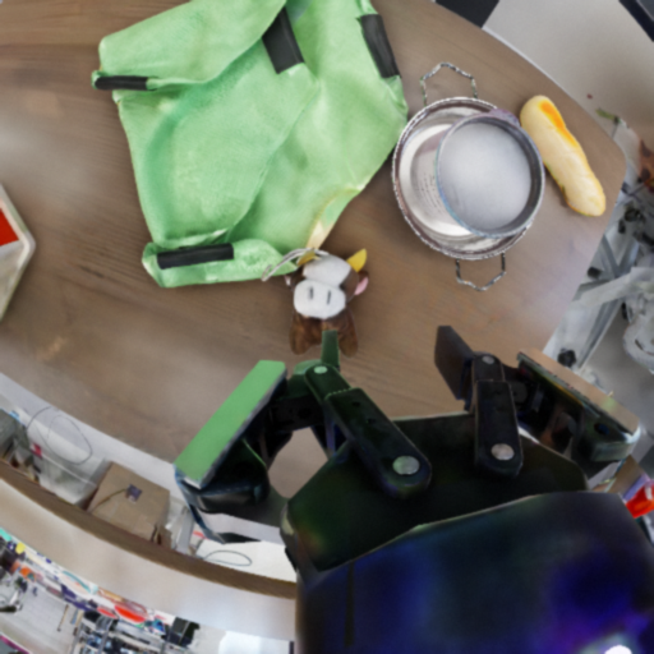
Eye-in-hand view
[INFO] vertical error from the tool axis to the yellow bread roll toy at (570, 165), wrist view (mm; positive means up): 112
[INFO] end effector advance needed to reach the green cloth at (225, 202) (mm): 56
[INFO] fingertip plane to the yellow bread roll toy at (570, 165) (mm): 40
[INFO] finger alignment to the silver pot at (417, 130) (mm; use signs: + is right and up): 28, 119
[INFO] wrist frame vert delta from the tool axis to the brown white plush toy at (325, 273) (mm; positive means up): 28
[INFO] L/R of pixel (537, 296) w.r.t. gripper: right
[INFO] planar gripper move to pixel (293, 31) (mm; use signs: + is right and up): -51, 185
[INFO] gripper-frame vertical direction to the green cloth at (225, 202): up
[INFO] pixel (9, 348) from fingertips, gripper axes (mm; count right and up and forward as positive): -364, -37, 58
